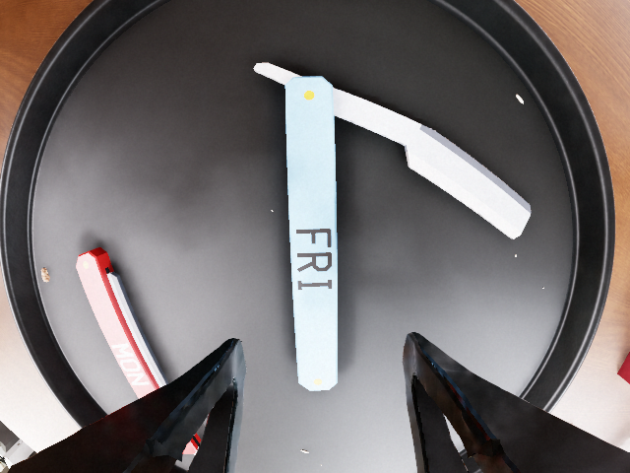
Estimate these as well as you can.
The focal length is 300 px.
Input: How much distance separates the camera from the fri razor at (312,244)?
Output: approximately 116 mm
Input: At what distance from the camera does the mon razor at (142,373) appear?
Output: approximately 132 mm
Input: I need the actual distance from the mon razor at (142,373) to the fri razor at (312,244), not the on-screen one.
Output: approximately 116 mm
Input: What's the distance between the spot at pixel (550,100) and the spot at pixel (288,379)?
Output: approximately 192 mm
